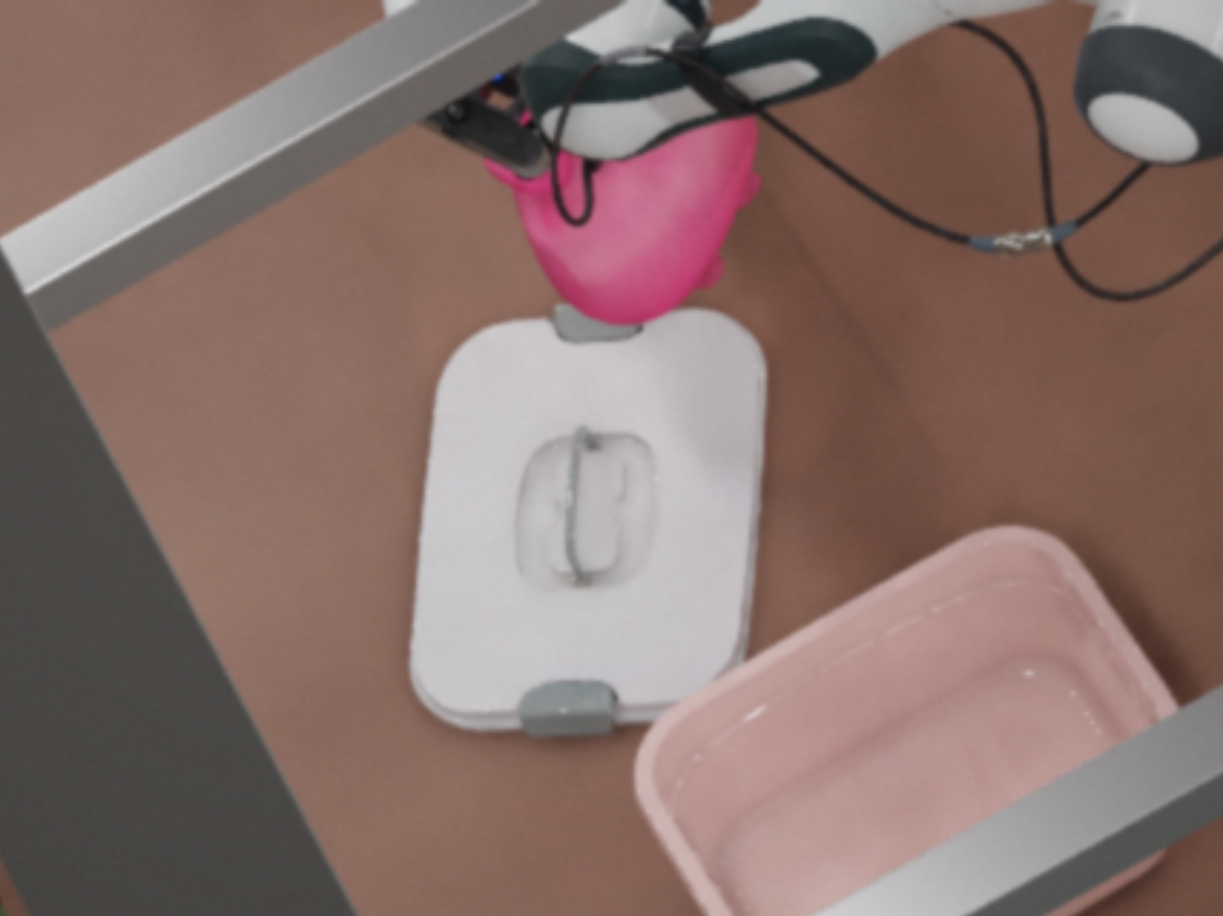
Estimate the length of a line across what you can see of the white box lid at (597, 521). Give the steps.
Physical span ≈ 24.6 cm
Edge pixels: (422, 509), (757, 533)
Span in the image = √((757 - 422)² + (533 - 509)²) = 336 px
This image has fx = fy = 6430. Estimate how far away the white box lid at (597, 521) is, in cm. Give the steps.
Distance = focal length × physical span / span in the image = 6430 × 24.6 / 336 = 470.8 cm
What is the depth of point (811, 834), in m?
4.345
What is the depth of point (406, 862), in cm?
441.8
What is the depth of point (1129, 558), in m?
4.393
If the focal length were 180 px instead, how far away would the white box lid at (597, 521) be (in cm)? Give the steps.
Distance = focal length × physical span / span in the image = 180 × 24.6 / 336 = 13.2 cm
